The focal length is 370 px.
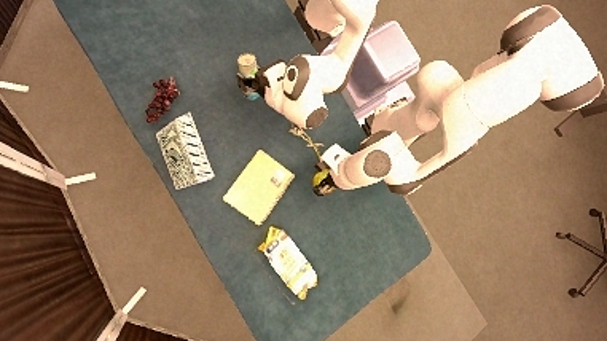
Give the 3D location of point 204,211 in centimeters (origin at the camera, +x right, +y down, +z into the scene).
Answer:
(-31.2, 12.7, 114.3)

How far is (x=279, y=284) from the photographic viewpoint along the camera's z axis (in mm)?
1190

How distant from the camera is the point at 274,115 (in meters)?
1.27

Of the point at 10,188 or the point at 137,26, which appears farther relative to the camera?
the point at 137,26

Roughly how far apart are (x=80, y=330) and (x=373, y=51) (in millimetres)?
1355

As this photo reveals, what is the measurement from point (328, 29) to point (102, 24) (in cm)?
76.7

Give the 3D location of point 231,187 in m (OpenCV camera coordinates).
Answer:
(-0.232, 0.054, 1.174)

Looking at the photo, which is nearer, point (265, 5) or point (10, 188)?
point (10, 188)

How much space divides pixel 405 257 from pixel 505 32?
829mm

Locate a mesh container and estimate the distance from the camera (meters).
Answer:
(171,133), 1.079 meters

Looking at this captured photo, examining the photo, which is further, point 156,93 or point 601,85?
point 156,93

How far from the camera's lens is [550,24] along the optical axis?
0.73 meters

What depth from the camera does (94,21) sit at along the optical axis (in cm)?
111.3

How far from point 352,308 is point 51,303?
2.938 feet

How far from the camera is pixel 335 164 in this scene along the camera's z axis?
1022 millimetres

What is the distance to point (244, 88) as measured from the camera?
3.507 ft

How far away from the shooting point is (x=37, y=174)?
4.159ft

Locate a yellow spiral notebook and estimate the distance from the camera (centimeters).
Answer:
(255, 196), 119.6 centimeters

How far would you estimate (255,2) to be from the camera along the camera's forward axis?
1.32 meters
